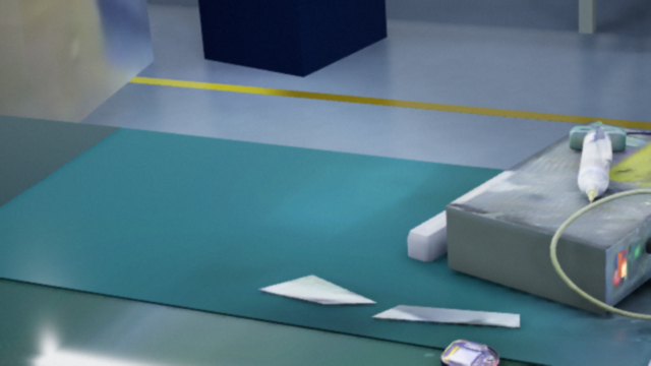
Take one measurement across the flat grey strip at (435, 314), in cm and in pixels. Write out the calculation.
Physical size ≈ 10.8 cm
Edges: (384, 311), (519, 321)
Size in the image = √((519 − 384)² + (321 − 311)²) = 135 px
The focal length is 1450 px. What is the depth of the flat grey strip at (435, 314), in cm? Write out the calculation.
Distance = focal length × physical size ÷ size in the image = 1450 × 10.8 ÷ 135 = 116.0 cm
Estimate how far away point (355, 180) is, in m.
1.419
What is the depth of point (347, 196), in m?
1.384
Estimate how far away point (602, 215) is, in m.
1.163
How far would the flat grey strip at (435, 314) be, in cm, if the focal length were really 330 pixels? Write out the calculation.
Distance = focal length × physical size ÷ size in the image = 330 × 10.8 ÷ 135 = 26.4 cm
